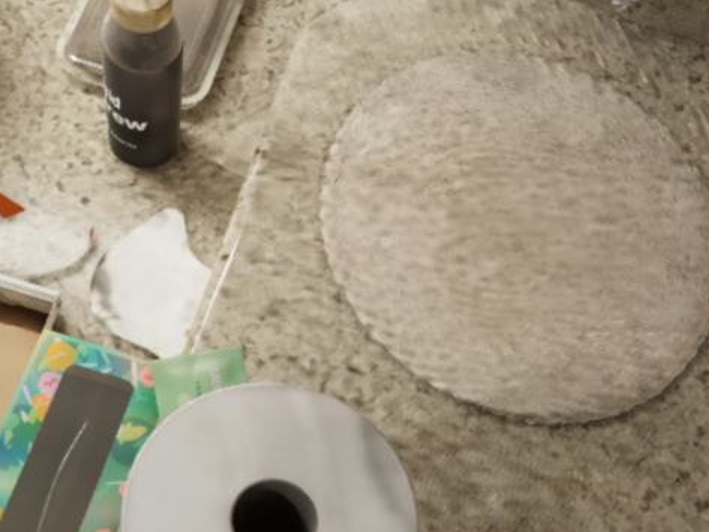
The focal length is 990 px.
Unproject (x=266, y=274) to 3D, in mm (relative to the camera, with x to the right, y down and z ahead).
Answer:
(-76, 8, 855)

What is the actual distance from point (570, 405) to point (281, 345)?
0.833 feet

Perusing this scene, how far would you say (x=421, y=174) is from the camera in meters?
0.922

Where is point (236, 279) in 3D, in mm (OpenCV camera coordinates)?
(-100, 12, 848)

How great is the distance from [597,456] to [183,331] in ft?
1.278

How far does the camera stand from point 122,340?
0.928 metres

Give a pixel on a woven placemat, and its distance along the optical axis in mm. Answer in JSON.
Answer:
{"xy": [577, 192], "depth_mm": 944}

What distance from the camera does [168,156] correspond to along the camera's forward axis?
1009 mm

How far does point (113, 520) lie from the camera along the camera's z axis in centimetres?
76.7

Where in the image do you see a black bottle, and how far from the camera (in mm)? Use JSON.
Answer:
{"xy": [141, 83], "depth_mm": 881}

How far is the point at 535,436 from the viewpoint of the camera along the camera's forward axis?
833 mm

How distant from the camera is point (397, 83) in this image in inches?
37.88

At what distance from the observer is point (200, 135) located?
1.040 m

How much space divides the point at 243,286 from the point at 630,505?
0.375m

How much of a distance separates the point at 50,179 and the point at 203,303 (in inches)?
10.01

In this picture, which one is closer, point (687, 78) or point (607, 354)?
point (607, 354)

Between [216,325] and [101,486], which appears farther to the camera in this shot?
[216,325]

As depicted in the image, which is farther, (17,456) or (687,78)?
(687,78)

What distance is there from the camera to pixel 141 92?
893 millimetres
